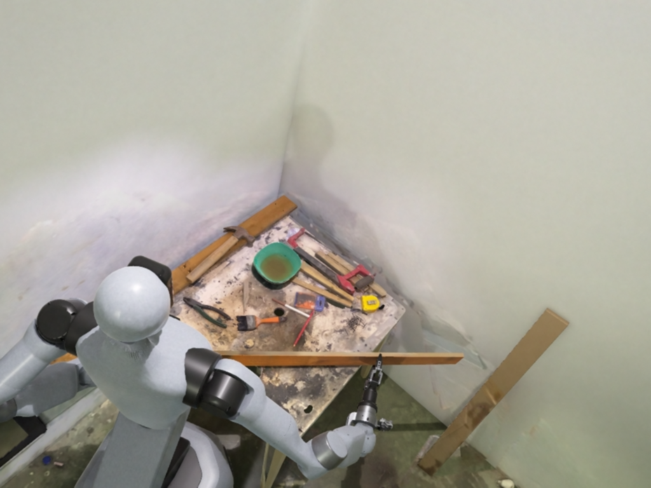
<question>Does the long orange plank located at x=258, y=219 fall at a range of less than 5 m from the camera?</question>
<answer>yes</answer>
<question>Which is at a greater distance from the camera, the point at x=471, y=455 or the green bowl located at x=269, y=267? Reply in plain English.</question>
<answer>The point at x=471, y=455, I'd say.</answer>
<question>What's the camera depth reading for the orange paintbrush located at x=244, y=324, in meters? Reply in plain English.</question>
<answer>I'd say 1.98 m.</answer>
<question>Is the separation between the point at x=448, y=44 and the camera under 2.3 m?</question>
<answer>yes</answer>
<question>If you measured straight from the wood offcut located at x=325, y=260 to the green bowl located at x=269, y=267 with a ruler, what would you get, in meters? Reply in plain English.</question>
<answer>Somewhere around 0.23 m.</answer>
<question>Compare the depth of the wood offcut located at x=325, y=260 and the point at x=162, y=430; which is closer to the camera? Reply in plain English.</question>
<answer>The point at x=162, y=430, by the look of it.</answer>
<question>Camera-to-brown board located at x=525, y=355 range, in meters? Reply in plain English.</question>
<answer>It's about 1.88 m away.</answer>
